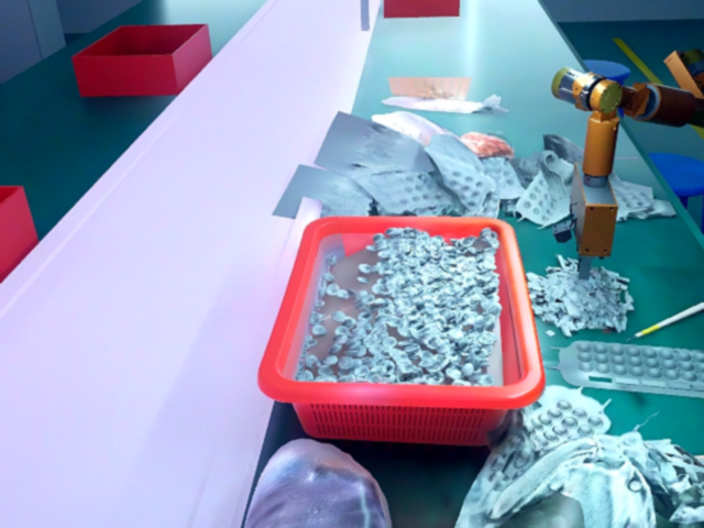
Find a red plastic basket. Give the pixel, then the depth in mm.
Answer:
(409, 414), 892 mm

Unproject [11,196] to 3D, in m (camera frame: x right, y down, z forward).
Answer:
(-0.634, -0.126, 1.379)

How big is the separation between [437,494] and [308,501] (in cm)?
19.1

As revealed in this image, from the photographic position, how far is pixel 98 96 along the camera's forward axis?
2.34 m

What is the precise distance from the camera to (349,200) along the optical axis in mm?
1518

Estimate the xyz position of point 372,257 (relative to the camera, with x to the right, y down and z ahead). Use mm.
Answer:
(32, -10, 1169)

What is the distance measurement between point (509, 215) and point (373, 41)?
1533 mm

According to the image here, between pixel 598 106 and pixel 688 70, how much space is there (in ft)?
1.08

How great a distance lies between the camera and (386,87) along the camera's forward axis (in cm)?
229.7

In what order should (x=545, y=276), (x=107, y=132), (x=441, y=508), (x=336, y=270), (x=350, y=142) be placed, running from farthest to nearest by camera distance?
(x=107, y=132) > (x=350, y=142) > (x=545, y=276) > (x=336, y=270) > (x=441, y=508)

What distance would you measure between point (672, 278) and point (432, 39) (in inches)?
70.57

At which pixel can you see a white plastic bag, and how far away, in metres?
[465,108], 2.056 metres

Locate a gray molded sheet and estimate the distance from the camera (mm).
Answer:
(538, 191), 1504 mm

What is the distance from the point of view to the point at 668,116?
113.7cm

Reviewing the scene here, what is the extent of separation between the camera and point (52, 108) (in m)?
2.25

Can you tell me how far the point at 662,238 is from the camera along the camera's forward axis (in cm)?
139.3

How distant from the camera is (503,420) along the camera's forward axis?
3.038 feet

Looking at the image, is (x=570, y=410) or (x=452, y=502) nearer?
(x=452, y=502)

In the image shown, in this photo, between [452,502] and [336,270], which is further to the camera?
[336,270]

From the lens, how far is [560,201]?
1531 mm
